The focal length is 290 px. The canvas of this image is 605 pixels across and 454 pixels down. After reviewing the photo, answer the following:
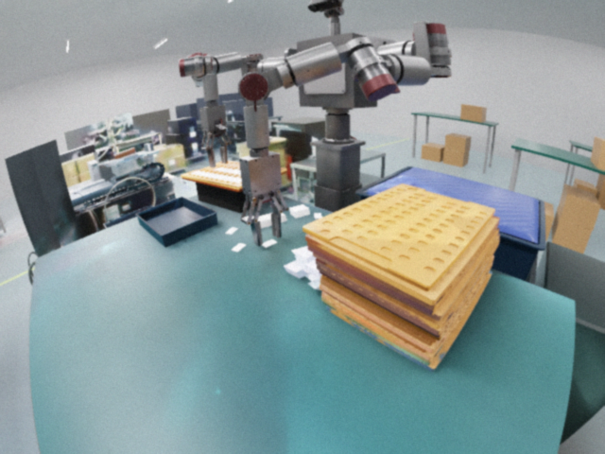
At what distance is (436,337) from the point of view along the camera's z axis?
1.071 feet

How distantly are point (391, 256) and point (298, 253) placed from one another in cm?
25.7

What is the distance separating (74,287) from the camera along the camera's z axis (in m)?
0.544

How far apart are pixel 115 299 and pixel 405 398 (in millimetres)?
572

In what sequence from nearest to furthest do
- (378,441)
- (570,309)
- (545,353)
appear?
(378,441), (545,353), (570,309)

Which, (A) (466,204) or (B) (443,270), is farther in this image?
(A) (466,204)

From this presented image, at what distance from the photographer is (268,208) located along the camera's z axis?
90.8cm

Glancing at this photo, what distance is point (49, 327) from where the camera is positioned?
1.359 feet

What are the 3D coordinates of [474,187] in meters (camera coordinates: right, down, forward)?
(0.601, -0.137, 0.885)

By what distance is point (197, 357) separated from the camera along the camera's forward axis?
0.395 m

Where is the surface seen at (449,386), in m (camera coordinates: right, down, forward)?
(0.203, 0.220, 0.322)

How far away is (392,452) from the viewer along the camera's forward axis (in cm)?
25.2

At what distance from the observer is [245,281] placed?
57.3 centimetres

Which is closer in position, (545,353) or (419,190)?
(545,353)

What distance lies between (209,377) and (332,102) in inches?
37.87

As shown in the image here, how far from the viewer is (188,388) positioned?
1.126 ft

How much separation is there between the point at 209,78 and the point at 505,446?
1.113 metres
